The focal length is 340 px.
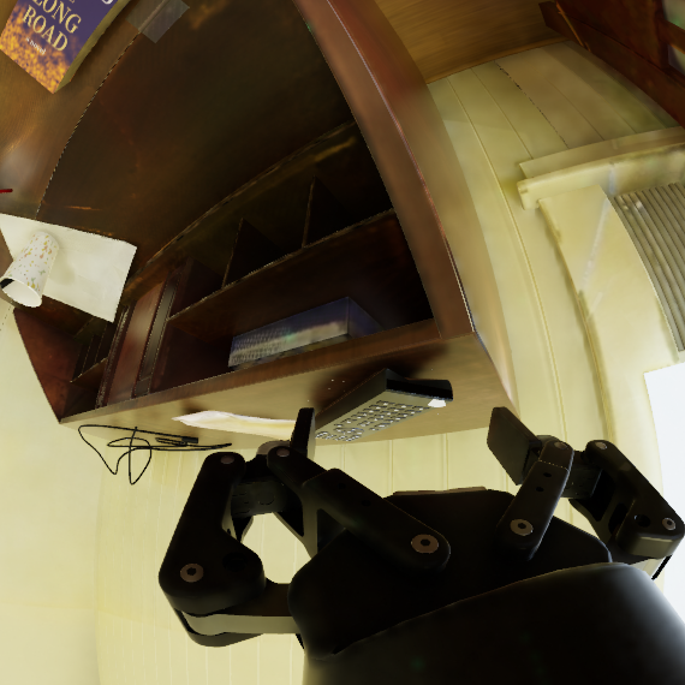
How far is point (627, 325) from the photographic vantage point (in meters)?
0.339

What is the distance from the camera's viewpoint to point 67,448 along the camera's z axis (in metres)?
0.991

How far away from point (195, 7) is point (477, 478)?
60.2 cm

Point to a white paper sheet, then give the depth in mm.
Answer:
[81,256], 469 mm

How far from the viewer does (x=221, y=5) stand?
178 millimetres

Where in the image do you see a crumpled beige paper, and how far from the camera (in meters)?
(226, 420), 0.372 meters

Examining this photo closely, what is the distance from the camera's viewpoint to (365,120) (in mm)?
158

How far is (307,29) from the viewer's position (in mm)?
208

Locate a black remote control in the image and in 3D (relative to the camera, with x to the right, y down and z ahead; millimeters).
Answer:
(345, 421), at (2, 60, 256)

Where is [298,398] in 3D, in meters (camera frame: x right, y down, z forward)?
(-0.038, 0.048, 0.293)

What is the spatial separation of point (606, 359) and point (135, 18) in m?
0.631

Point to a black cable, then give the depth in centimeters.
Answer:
(189, 439), 51.9 centimeters

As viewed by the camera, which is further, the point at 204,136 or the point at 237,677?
the point at 237,677

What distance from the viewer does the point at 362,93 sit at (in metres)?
0.152

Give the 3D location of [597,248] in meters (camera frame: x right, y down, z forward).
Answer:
(0.375, -0.141, 0.396)

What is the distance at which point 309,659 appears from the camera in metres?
0.043

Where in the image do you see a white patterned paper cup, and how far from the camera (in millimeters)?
(28, 262), 368 millimeters

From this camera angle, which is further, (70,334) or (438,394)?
(70,334)

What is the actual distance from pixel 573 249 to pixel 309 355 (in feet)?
1.428

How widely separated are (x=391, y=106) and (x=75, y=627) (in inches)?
68.18

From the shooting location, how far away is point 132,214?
15.81 inches

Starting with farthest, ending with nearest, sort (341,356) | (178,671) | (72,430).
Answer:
1. (72,430)
2. (178,671)
3. (341,356)
